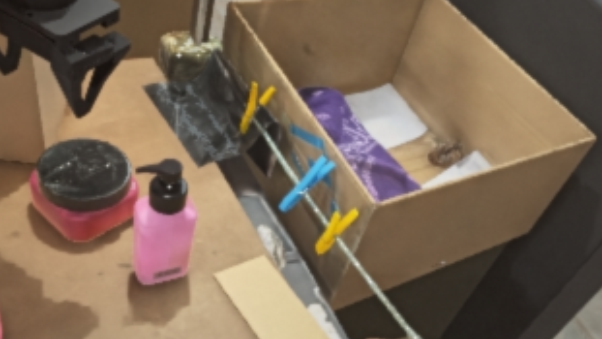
The camera sees the surface at (x=597, y=332) at a depth of 78 inches.
How much farther the surface at (x=393, y=167) is than the surface at (x=237, y=123) from the camera: 7 inches.
The distance between the lens and the beige rectangular card seen at (x=256, y=303) is 28 inches.
Between the surface at (x=304, y=128) and the beige rectangular card seen at (x=256, y=303), the distance is 10 inches.
